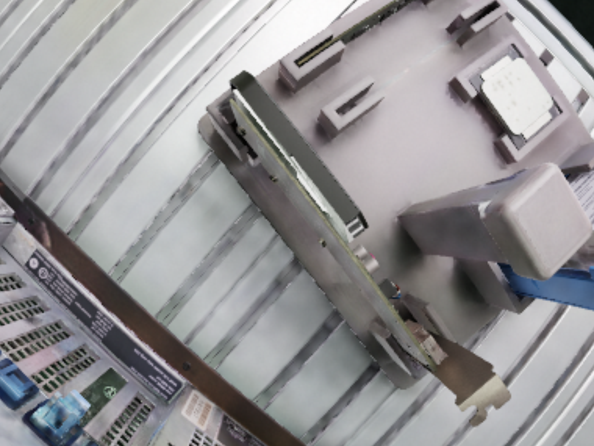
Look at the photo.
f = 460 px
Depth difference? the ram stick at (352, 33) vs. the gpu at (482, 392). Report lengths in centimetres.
11.0cm.
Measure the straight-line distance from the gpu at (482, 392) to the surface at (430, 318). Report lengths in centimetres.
8.3cm.
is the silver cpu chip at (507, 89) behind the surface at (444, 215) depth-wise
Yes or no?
Yes.
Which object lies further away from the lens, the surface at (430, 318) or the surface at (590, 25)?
The surface at (590, 25).
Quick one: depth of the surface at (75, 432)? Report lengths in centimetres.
13.2cm.
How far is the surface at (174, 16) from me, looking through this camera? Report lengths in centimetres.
27.7cm.
